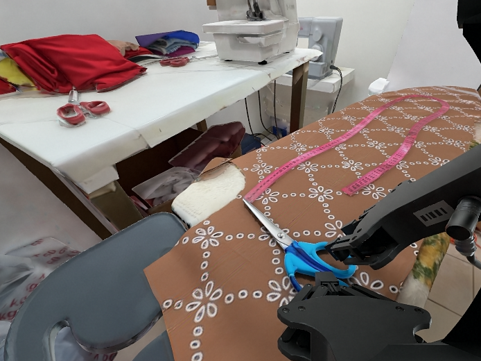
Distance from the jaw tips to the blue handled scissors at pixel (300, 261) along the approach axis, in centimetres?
1.8 centimetres
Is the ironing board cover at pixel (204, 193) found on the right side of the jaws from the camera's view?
No
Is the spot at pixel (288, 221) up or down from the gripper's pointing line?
Up
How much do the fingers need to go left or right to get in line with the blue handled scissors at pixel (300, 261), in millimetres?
Left 17 millimetres
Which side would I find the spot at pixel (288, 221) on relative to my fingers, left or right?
Left
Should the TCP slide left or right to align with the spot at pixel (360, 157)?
Right
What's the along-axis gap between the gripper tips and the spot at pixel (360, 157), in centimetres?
19.8 centimetres
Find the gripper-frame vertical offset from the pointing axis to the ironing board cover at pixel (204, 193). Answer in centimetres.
Up 7.7 centimetres
